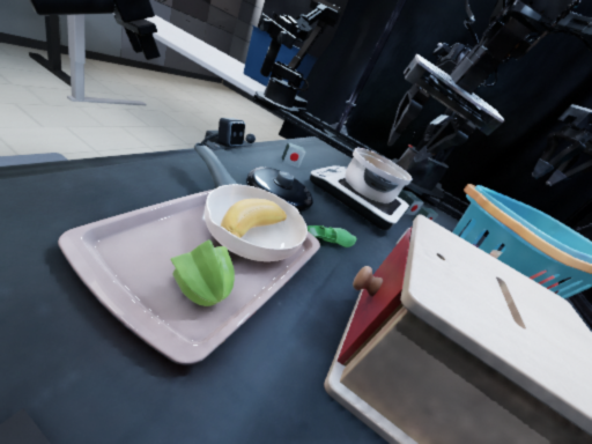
Between the yellow banana located at (237, 215) and the small block located at (293, 150), how far is it? Roughly is fine.
12in
I'd like the distance from the camera to the small block located at (293, 150). Roughly is fine.
21in
How far off is the white pot located at (391, 180) from point (442, 45)? Roughly is fine.
8in
Which lies at the greater depth: point (281, 256) or the white pot located at (391, 180)?
the white pot located at (391, 180)
I want to know how far point (553, 94) is from the camera. Roughly is fine.
28in
How far off is point (281, 256) from the white slab located at (386, 217)? Roughly is fine.
10in
What's farther from the viewpoint: the white slab located at (386, 217) or the yellow banana located at (237, 215)?
the white slab
Depth to point (67, 431), please. Roughly is fine.
5in
